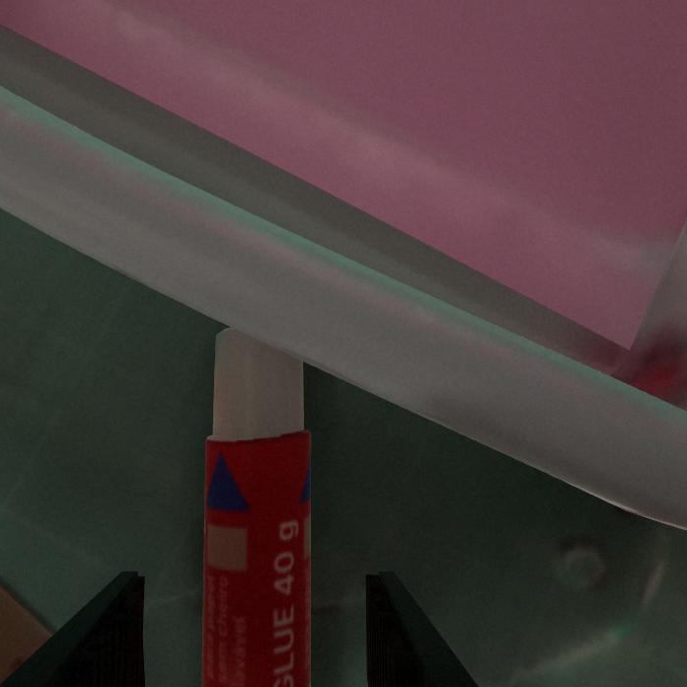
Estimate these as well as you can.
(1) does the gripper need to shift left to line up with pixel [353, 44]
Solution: No.
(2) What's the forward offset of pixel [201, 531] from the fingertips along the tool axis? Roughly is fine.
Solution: Pixel [201, 531] is 3 cm ahead.
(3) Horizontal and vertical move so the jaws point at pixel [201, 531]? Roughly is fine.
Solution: Move the gripper 2 cm to the left and 2 cm up.
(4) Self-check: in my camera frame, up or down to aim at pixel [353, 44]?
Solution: That's a move up.
